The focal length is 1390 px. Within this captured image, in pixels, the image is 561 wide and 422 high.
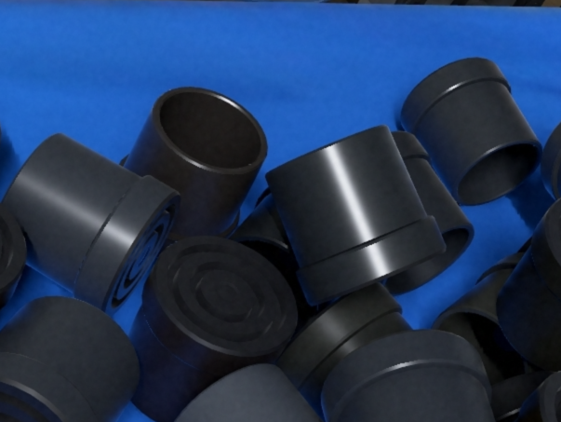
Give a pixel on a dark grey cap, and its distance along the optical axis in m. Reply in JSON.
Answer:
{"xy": [393, 401], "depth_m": 0.254}

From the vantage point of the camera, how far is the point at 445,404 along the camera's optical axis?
252mm

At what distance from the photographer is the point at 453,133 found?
38.7 cm

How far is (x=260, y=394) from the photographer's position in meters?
0.278

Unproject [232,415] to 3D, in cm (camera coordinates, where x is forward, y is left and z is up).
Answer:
(27.5, 1.0, -4.0)

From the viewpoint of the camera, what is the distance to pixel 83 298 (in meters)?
0.303

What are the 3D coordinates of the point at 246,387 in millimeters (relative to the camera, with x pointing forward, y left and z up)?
(279, 7, -35)

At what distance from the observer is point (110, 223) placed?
29.6 cm

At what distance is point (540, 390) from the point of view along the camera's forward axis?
0.265 m

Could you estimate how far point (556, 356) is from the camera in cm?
31.5

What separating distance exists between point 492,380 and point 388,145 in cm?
8.2

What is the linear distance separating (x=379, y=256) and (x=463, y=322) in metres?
0.071

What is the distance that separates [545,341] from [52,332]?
0.373 ft

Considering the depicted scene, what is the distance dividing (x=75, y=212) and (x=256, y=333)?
4.7 centimetres

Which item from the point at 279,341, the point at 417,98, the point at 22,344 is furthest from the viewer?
the point at 417,98

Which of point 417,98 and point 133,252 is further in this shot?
point 417,98

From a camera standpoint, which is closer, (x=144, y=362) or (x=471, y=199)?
(x=144, y=362)

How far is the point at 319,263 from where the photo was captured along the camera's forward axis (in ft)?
0.961
